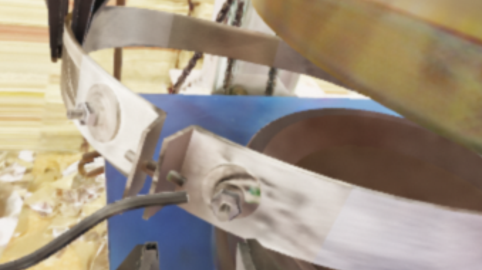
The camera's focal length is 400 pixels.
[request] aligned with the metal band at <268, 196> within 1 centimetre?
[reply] no
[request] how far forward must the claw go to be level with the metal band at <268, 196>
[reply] It's 3.1 centimetres.
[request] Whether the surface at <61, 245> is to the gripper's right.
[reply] no
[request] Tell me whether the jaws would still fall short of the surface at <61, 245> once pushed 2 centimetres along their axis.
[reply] no
